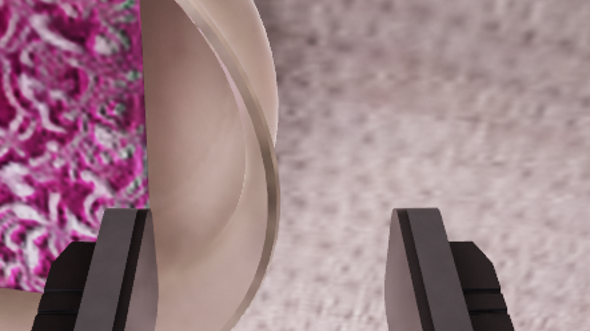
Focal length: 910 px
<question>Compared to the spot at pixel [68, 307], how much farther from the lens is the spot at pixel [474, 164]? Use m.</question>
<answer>0.085</answer>
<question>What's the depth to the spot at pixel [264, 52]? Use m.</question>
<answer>0.170</answer>
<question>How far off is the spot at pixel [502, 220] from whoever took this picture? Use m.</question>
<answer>0.221</answer>
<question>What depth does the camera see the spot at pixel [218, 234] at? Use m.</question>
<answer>0.197</answer>
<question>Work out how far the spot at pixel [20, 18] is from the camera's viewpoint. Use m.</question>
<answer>0.173</answer>
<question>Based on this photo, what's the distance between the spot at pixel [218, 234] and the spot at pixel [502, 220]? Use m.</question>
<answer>0.070</answer>
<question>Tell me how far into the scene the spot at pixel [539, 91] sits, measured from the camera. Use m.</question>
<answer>0.200</answer>
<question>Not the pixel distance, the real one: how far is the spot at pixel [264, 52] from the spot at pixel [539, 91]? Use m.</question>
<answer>0.066</answer>
